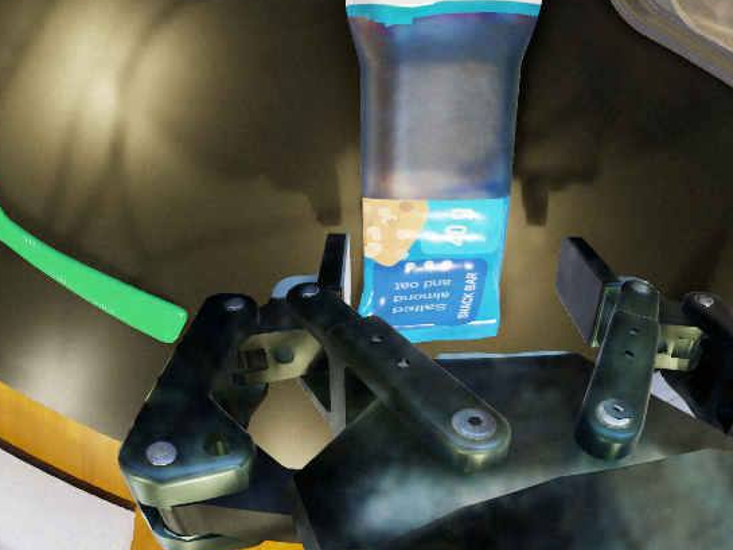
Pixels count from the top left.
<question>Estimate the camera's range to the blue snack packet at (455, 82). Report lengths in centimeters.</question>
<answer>That's 14.6 cm.</answer>
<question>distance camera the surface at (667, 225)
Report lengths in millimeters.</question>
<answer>Somewhere near 186 mm.</answer>
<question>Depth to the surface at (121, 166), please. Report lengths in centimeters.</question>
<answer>Its depth is about 17.6 cm.</answer>
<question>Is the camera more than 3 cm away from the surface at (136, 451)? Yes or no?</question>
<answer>Yes.</answer>
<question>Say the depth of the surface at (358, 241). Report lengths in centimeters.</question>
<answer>19.1 cm, roughly.</answer>
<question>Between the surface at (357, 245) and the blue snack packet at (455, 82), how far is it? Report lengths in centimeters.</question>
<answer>About 7.4 cm apart.</answer>
